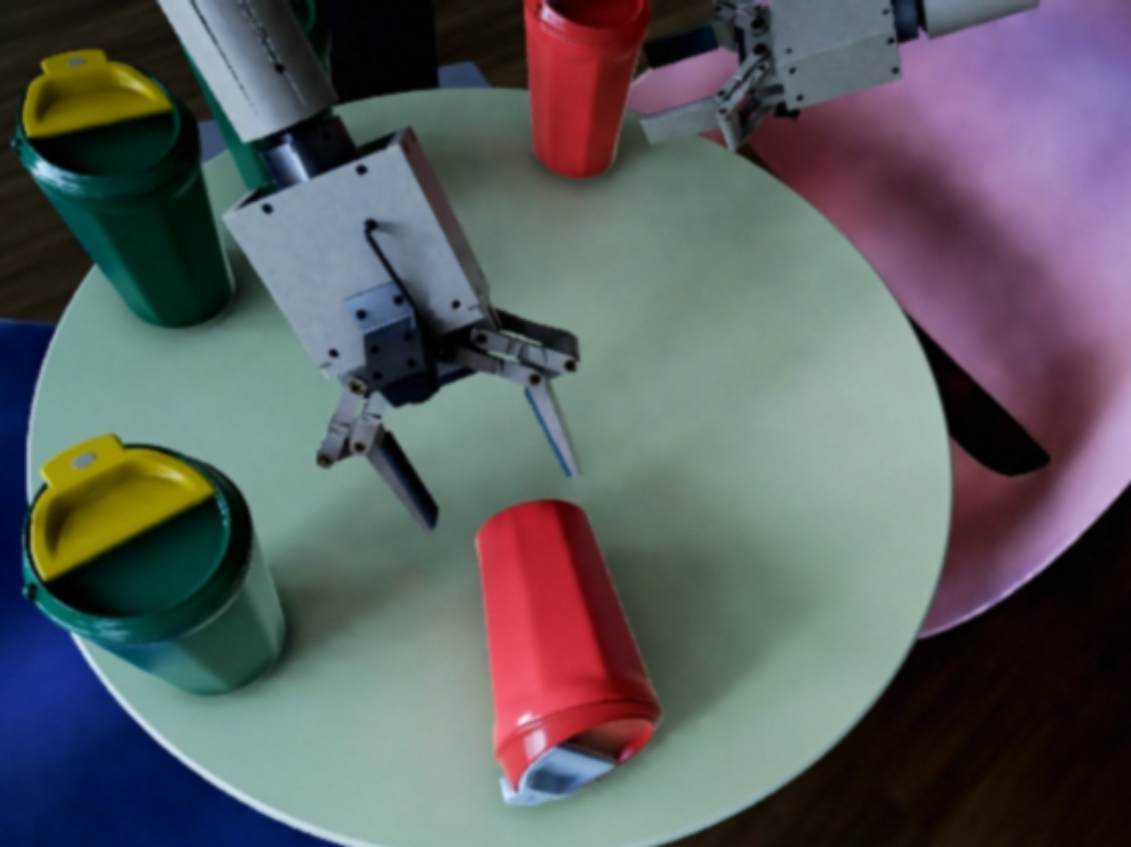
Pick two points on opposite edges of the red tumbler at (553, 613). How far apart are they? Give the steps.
Actual size ≈ 7.1 cm
Endpoints: (487, 631), (618, 596)
Size in the image = √((618 − 487)² + (631 − 596)²) = 136 px
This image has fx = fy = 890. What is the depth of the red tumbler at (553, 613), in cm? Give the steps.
Distance from the camera = focal length × actual size ÷ size in the image = 890 × 7.1 ÷ 136 = 46.5 cm
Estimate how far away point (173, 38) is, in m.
1.642
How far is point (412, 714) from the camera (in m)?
0.489
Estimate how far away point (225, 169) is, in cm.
64.6
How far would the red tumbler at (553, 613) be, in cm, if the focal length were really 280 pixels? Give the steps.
Distance from the camera = focal length × actual size ÷ size in the image = 280 × 7.1 ÷ 136 = 14.6 cm
